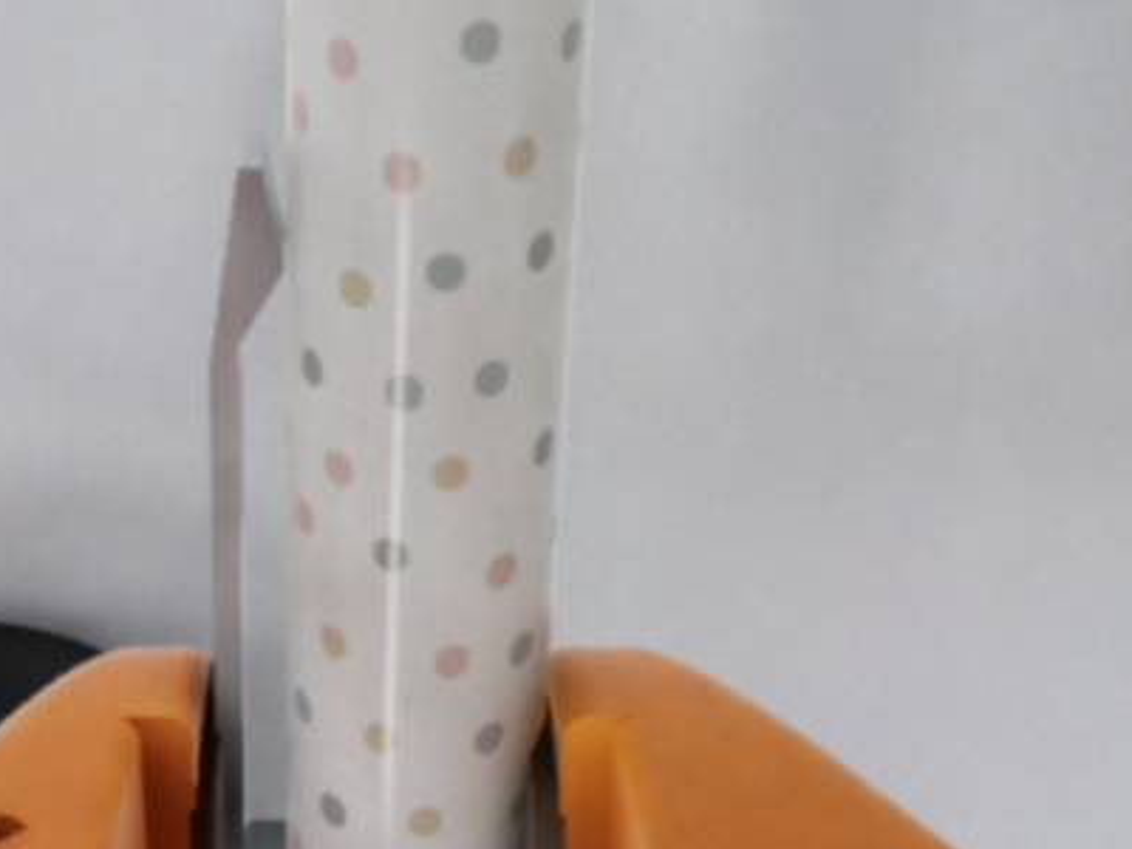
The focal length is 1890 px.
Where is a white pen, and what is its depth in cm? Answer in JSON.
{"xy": [386, 369], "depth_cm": 6.6}
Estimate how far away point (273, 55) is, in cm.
13.1
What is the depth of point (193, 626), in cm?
15.1
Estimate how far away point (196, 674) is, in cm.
7.6
